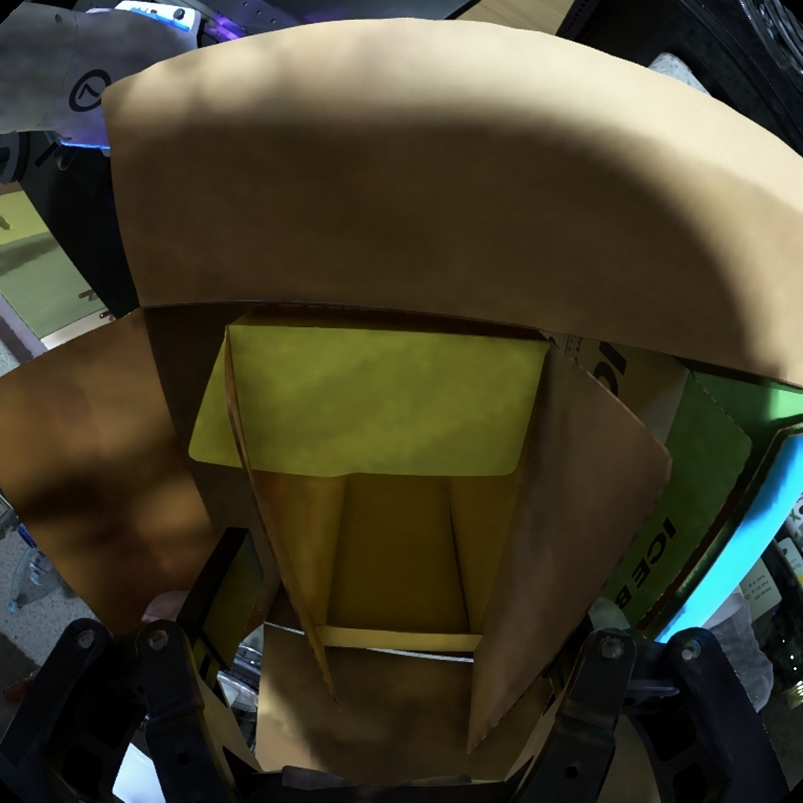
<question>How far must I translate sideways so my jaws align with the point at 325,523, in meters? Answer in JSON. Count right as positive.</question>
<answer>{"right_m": -0.030}</answer>
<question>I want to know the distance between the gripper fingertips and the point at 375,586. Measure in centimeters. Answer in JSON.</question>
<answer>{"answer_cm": 7.5}</answer>
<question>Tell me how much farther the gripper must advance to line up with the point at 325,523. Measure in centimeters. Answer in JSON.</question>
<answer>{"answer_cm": 4.4}</answer>
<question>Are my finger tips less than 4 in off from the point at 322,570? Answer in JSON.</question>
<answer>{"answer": true}</answer>
